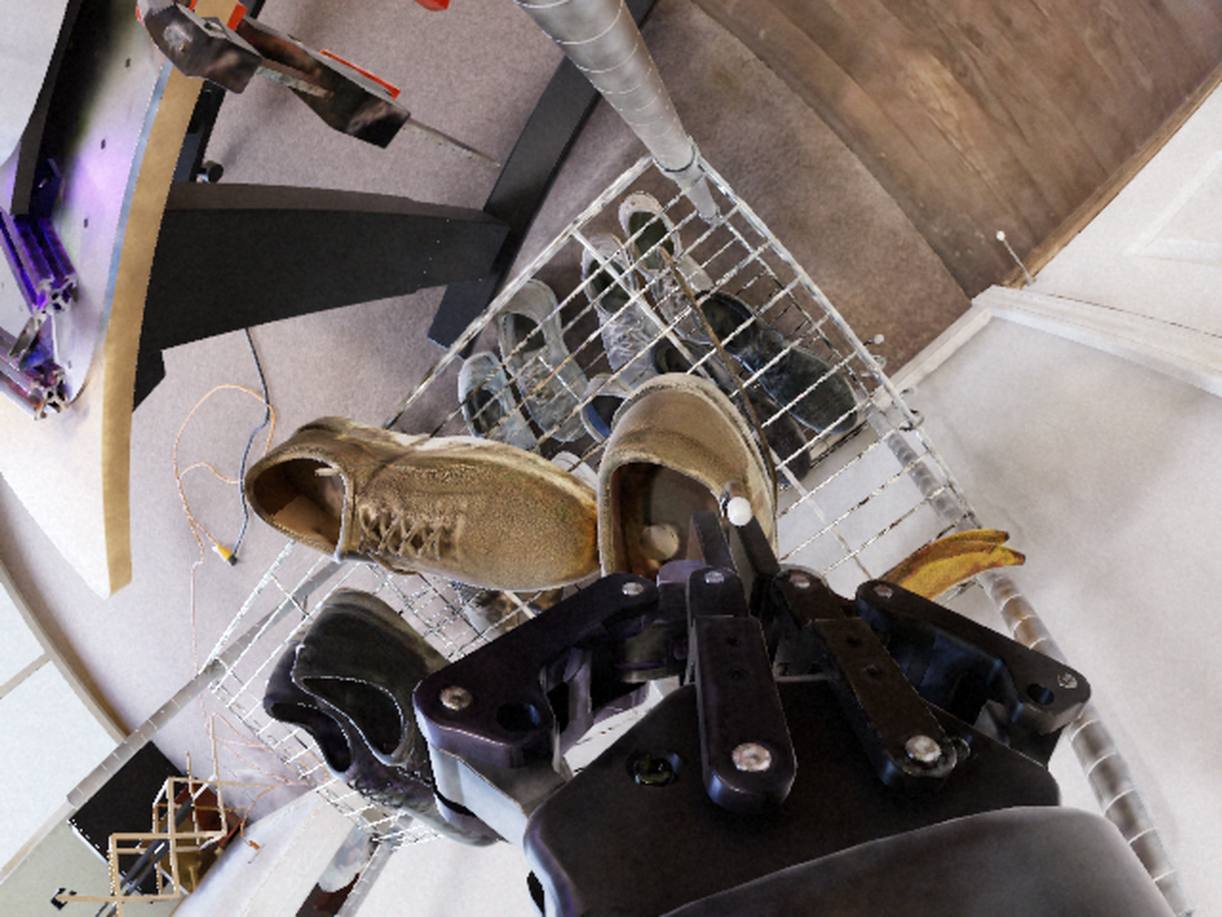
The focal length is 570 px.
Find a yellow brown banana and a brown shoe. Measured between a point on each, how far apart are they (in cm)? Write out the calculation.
Yellow brown banana: at (936, 572), depth ≈ 32.8 cm
Brown shoe: at (512, 518), depth ≈ 36.5 cm
Gap across the image ≈ 27.8 cm
Depth gap = 36.5 − 32.8 = 3.7 cm
Distance = √(gap across the image² + depth gap²) = √(27.8² + 3.7²) = 28.0 cm
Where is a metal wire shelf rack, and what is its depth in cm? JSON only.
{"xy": [592, 33], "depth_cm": 11.5}
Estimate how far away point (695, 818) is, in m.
0.07
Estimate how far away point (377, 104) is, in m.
0.20
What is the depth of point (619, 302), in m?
0.91
